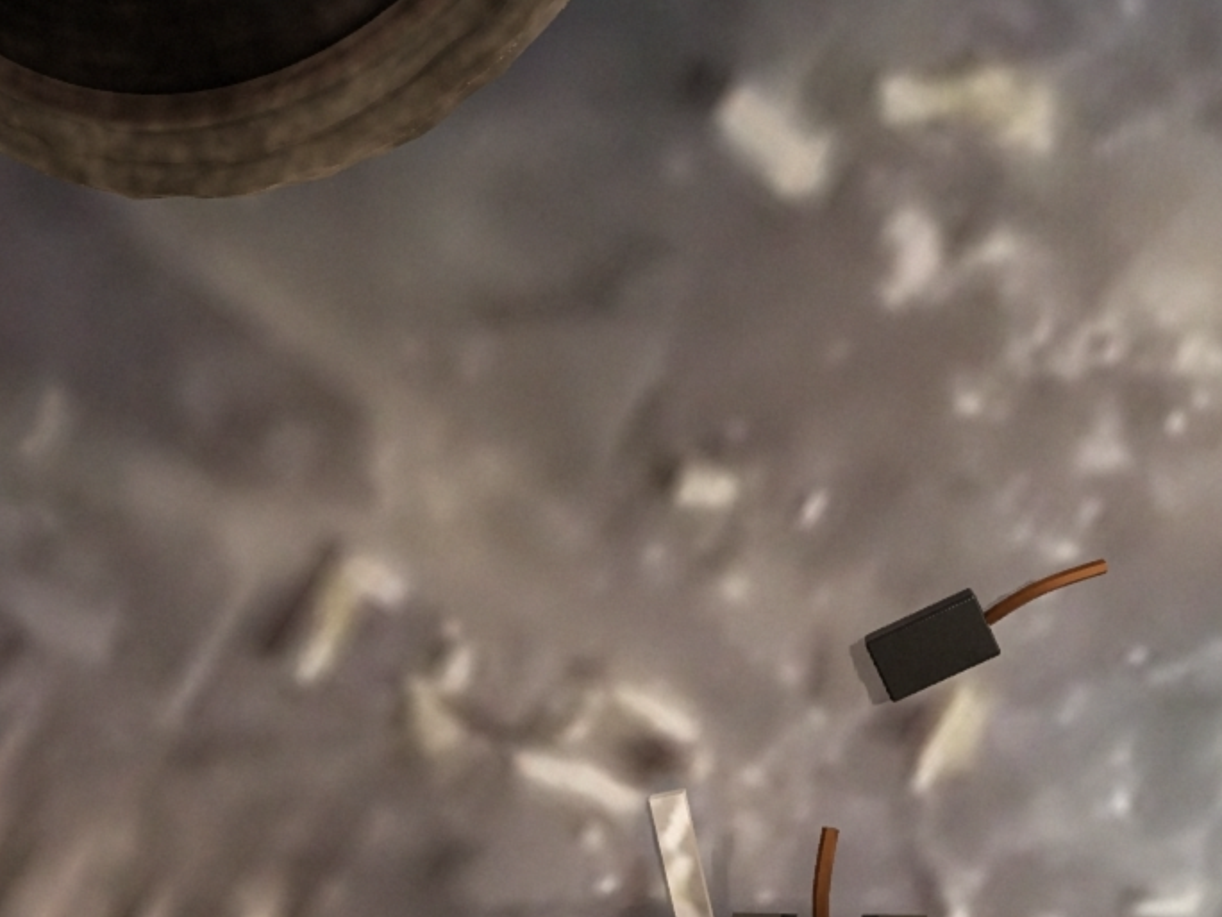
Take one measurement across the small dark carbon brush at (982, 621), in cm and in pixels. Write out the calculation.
Real span ≈ 2.9 cm
Endpoints: (877, 670), (1106, 564)
Span in the image = √((1106 − 877)² + (670 − 564)²) = 252 px
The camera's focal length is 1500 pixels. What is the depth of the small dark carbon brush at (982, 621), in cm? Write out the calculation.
Depth = focal length × real span / span in the image = 1500 × 2.9 / 252 = 17.3 cm
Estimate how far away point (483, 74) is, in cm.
13.7
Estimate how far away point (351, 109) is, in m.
0.138
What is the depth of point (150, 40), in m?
0.139
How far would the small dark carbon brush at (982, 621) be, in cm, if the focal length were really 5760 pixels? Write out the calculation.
Depth = focal length × real span / span in the image = 5760 × 2.9 / 252 = 66.3 cm
